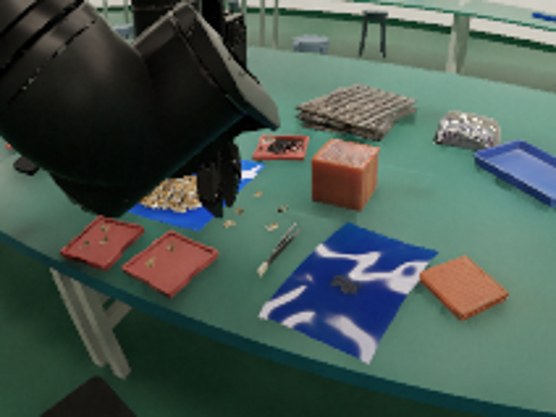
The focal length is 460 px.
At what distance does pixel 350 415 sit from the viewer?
1.207 metres

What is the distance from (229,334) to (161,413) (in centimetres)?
90.7

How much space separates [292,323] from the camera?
1.737 ft

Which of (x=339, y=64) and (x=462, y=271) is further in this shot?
(x=339, y=64)

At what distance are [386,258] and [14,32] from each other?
21.21 inches

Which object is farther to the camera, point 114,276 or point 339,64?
point 339,64

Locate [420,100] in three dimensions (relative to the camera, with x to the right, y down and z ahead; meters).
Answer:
(0.371, -0.289, 1.167)

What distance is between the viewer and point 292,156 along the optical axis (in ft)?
2.897

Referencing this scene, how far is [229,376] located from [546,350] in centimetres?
108.3

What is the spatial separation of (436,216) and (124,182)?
0.563 metres

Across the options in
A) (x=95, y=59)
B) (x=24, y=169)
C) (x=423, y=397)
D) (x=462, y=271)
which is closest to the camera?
(x=95, y=59)

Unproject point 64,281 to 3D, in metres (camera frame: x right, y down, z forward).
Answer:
(-0.620, 0.200, 1.232)

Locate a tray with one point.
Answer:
(72, 250)

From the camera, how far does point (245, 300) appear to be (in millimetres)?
573

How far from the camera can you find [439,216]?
0.699 metres

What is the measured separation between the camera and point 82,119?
0.638ft

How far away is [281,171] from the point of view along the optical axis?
852mm

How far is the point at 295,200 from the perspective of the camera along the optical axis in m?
0.764

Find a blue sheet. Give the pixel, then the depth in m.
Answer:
(323, 297), 0.558 m

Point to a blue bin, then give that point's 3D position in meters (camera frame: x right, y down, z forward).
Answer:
(520, 161), at (0.488, -0.098, 0.846)
